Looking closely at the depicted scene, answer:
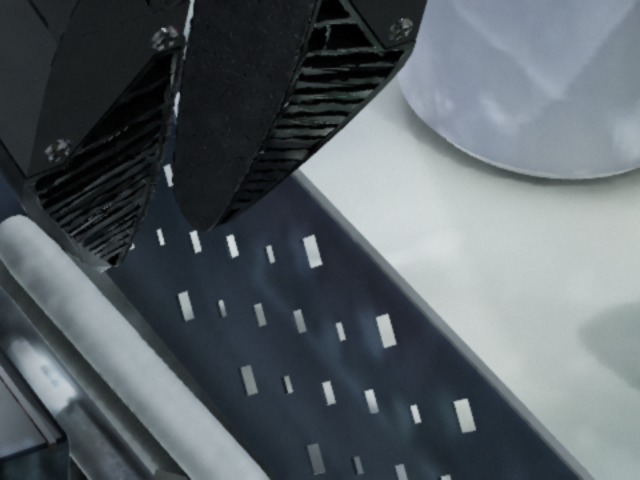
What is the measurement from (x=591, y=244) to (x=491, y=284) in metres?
0.03

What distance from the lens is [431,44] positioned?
61.1 cm

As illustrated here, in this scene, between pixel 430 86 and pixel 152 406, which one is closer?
pixel 152 406

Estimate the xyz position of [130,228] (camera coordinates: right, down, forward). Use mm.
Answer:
(-32, -2, 452)

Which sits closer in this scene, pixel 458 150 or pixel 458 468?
pixel 458 468

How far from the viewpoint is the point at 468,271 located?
0.59 metres

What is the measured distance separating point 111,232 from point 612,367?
0.510 feet

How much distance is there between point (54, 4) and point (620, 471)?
0.644 ft

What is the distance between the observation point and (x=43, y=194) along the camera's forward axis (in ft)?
1.39

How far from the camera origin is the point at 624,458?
546 mm

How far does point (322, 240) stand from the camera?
0.50 meters

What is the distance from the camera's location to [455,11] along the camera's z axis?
23.56 inches

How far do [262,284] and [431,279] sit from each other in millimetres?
75

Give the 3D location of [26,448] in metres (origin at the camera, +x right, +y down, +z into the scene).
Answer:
(-0.049, 0.035, 0.453)

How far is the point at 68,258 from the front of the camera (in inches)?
22.18

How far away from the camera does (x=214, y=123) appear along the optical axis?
18.10 inches

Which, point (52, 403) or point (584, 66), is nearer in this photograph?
point (52, 403)
